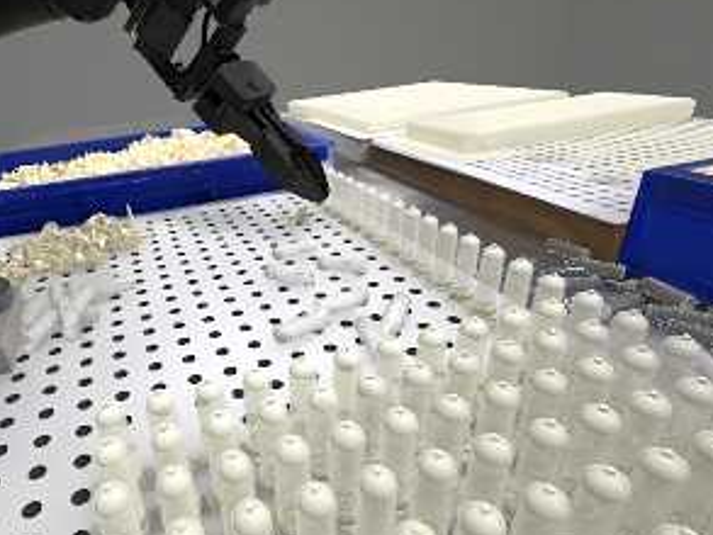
<question>Straight-line distance, the surface at x=256, y=86 to the standing capped tube at x=461, y=293 (centimetres)? Roughly is fine.</question>
<answer>30 centimeters</answer>
<question>For the surface at x=98, y=258 and the surface at x=20, y=424, whose distance to the camera is larger?</question>
<answer>The surface at x=98, y=258</answer>
<question>Depth check: is the surface at x=156, y=25 in front of the surface at x=229, y=390 from the camera's point of view? Answer yes or no.</question>
<answer>No</answer>
<question>Let me know the depth of the surface at x=217, y=531. [centimetres] Roughly is fine.</question>
<answer>20 centimeters</answer>
<question>does the standing capped tube at x=461, y=293 sit further than 21 centimeters away from the lens
Answer yes or no.</question>
<answer>Yes</answer>
